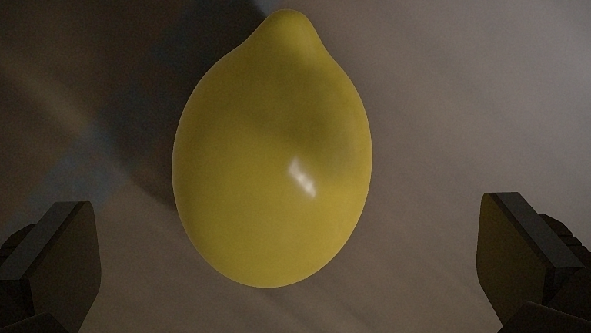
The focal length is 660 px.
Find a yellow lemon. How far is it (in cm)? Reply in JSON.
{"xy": [255, 163], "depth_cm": 17.7}
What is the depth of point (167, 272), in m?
0.256
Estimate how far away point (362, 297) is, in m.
0.261
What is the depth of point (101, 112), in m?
0.234
